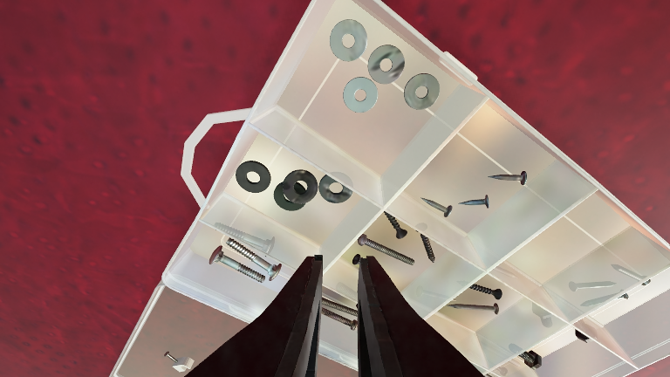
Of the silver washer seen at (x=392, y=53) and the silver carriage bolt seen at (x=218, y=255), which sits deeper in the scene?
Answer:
The silver carriage bolt is the farther one.
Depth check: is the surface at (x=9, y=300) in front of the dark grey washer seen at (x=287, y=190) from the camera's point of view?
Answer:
No
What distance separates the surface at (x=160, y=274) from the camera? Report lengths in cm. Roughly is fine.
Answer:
Its depth is about 18 centimeters.
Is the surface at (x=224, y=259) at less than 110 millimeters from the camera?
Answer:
No
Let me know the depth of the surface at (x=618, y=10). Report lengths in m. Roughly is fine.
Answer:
Estimated at 0.11 meters.
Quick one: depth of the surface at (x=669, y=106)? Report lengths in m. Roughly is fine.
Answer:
It's roughly 0.12 meters from the lens.
